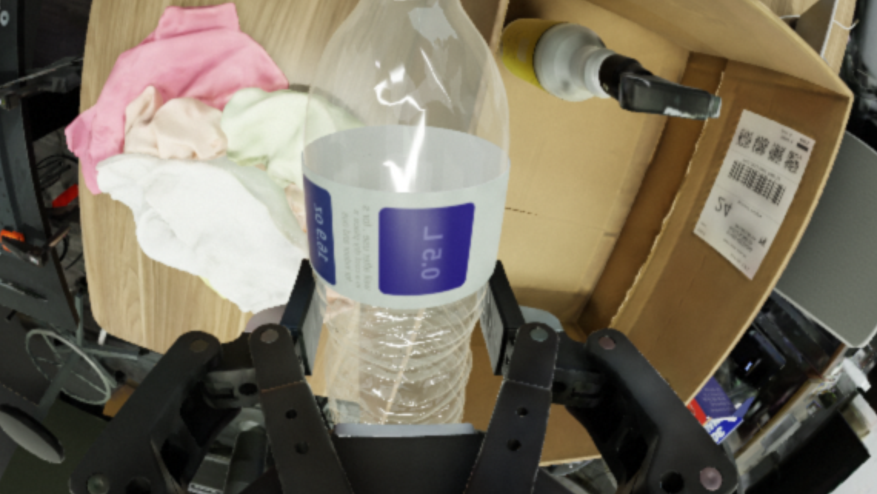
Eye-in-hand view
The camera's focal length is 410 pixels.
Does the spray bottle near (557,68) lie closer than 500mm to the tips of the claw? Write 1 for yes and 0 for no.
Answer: 1
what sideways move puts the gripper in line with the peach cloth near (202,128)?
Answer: Left by 192mm
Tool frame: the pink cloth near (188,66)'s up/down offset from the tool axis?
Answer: Up by 58mm
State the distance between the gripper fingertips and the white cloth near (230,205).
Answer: 287mm
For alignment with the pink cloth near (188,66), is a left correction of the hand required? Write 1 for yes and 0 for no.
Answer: 1
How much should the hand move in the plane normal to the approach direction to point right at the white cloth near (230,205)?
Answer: Left by 166mm, then down by 75mm
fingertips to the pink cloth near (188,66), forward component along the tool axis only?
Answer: 296mm
